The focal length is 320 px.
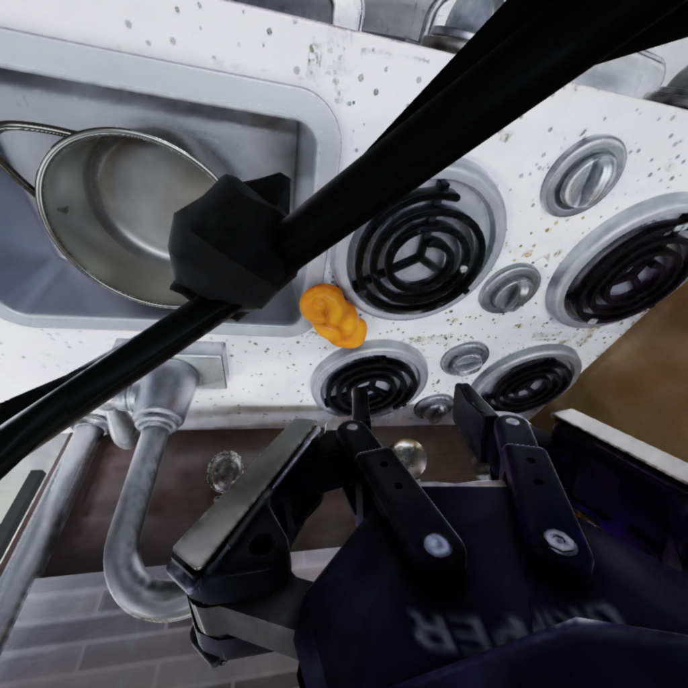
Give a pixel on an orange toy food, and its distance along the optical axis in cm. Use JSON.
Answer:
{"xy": [350, 327], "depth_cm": 27.2}

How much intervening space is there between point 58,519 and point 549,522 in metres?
0.397

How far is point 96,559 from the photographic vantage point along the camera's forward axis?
0.968ft

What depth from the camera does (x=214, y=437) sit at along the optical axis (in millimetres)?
396

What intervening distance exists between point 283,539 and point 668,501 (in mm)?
99

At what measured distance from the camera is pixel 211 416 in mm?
382

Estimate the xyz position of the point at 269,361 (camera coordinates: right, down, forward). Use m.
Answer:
(-0.076, 0.017, 0.324)

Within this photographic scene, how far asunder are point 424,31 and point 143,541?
52.2 cm

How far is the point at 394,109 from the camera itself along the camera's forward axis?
0.183m

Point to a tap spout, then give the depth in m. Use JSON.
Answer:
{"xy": [145, 603], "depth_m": 0.176}

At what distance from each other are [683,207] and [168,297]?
41.0cm

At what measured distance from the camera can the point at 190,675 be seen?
0.239m

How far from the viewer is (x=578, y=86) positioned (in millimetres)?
186

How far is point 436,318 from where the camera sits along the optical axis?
12.13 inches

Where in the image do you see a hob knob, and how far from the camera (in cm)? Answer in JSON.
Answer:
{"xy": [464, 363], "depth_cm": 34.7}

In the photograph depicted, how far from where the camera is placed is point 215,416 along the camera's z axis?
1.254 feet

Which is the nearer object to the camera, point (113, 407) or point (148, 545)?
point (113, 407)

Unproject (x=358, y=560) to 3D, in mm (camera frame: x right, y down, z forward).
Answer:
(3, 48, 70)

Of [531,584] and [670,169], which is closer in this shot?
[531,584]

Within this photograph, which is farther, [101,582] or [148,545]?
[148,545]
